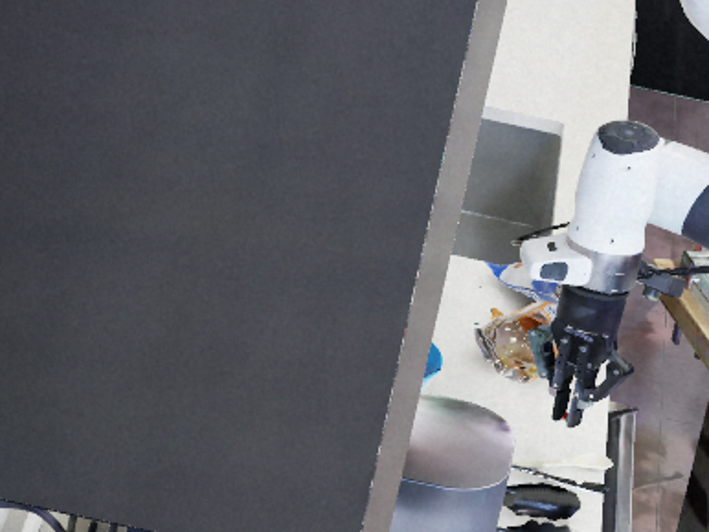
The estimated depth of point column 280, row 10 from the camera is 2.5 m.
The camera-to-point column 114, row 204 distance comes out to 2.6 m.
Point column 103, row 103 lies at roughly 2.6 m from the camera.
